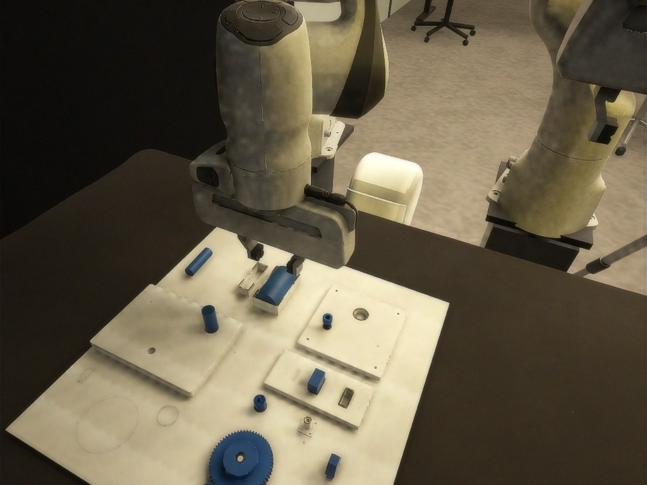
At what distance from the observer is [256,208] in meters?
0.434

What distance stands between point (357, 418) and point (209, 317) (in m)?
0.206

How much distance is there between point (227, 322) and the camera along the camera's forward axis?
0.534m

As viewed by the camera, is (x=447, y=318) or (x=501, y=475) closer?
(x=501, y=475)

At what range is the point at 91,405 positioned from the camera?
462mm

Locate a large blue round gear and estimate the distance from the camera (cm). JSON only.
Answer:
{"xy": [223, 475], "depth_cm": 40.6}

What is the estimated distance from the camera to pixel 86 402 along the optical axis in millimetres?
464

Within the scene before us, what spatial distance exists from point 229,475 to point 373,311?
0.852 feet

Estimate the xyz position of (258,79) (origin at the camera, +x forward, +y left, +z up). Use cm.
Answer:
(34.5, 5.4, 13.4)

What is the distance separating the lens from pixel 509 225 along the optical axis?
0.731 metres

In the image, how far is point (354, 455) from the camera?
1.421ft

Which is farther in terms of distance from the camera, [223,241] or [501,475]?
[223,241]

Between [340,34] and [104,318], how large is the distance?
457mm

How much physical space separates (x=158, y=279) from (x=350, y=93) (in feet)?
1.252

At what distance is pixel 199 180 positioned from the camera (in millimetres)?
463

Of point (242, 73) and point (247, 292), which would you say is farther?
point (247, 292)

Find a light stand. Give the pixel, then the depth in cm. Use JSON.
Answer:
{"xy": [627, 250], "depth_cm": 98.1}

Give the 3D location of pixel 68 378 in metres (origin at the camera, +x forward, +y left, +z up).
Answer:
(0.484, 0.294, -0.157)

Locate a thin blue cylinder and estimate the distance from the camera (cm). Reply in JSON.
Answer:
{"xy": [203, 257], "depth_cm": 62.1}

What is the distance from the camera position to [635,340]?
56.2cm

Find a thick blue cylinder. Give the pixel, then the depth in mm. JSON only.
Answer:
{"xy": [284, 279], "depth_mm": 570}
